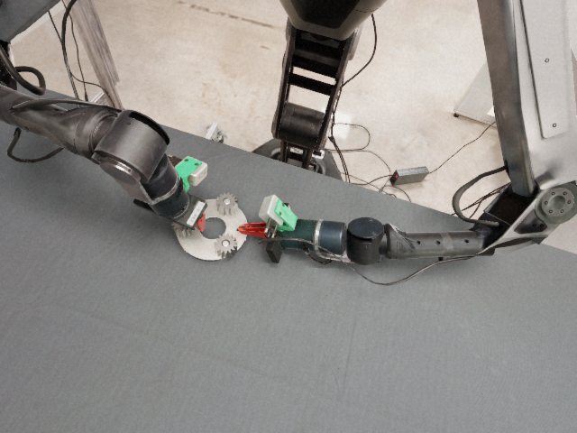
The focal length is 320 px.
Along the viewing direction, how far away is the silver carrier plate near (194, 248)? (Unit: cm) 60.0 cm
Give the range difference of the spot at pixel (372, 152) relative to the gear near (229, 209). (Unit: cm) 142.3 cm
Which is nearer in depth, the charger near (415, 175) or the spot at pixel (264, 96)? the charger near (415, 175)
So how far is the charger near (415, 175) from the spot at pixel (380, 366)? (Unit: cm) 156.6 cm
